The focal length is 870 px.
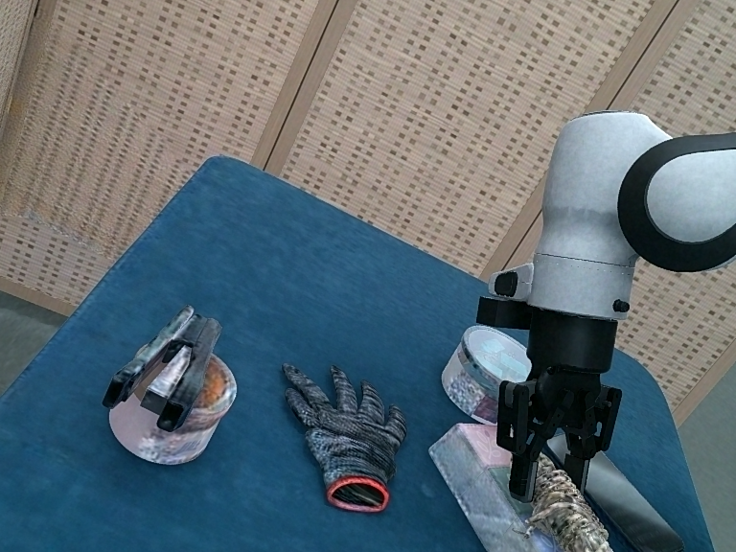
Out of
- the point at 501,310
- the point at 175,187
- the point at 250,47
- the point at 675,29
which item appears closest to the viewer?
the point at 501,310

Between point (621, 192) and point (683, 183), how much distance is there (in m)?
0.05

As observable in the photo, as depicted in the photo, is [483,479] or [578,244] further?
[483,479]

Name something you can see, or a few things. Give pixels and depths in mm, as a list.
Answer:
- clear round tub [470, 391]: 938 mm
- black stapler [185, 340]: 685 mm
- gray knitted glove [356, 470]: 758 mm

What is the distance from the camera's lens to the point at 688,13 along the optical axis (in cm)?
145.2

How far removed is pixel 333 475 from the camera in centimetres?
74.8

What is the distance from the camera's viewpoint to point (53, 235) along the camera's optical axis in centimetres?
176.7

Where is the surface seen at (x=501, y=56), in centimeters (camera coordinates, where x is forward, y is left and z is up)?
(152.8, -23.5, 38.6)

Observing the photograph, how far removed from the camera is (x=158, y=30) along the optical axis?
1.55 m

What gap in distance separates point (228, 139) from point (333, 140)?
0.20 meters

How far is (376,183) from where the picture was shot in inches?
65.64

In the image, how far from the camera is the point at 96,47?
1568 millimetres

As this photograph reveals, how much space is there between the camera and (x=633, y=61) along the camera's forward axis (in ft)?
4.92

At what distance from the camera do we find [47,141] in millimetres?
1663

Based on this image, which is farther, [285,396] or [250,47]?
[250,47]

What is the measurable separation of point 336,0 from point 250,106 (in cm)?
25.5

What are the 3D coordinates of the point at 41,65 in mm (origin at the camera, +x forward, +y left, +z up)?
(1587, 596, 384)

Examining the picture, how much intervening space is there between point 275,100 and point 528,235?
54.3cm
